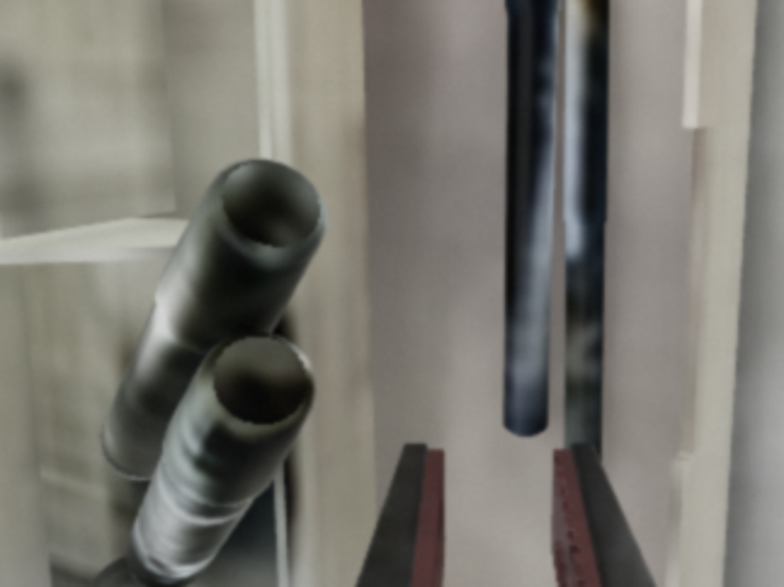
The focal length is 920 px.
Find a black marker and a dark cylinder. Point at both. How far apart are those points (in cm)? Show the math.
Black marker: pixel (239, 277), depth ≈ 12.3 cm
Dark cylinder: pixel (231, 466), depth ≈ 13.3 cm
Offset in the image plane ≈ 2.8 cm
Depth offset = 13.3 − 12.3 = 1.0 cm
Straight-line distance = √(offset in the image plane² + depth offset²) = √(2.8² + 1.0²) = 3.0 cm
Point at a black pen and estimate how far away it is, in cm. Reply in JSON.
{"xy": [520, 379], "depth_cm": 18.8}
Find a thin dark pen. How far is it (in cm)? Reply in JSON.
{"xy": [581, 331], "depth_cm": 18.1}
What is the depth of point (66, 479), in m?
0.226
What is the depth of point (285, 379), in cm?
13.1
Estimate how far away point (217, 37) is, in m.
0.180
